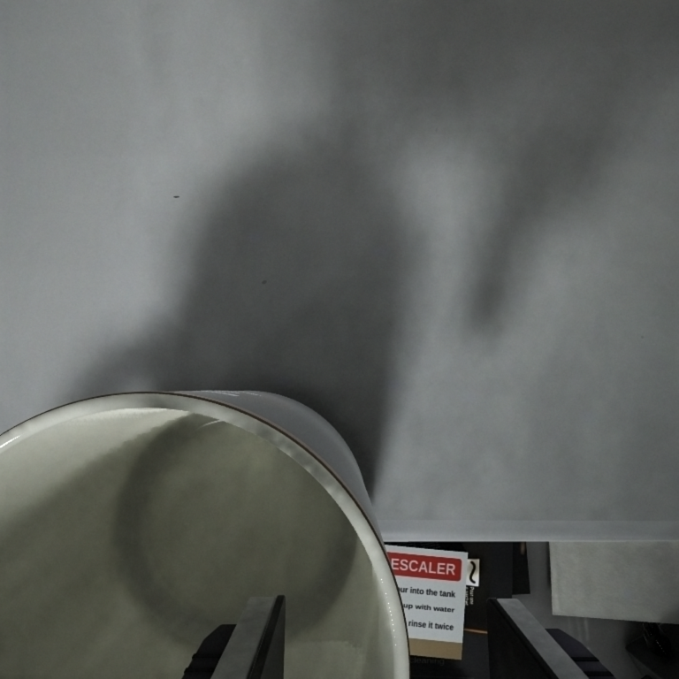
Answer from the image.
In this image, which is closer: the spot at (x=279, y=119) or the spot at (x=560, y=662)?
spot at (x=560, y=662)
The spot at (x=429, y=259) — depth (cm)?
17.1
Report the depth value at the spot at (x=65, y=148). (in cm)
17.6
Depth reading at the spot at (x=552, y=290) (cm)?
16.9
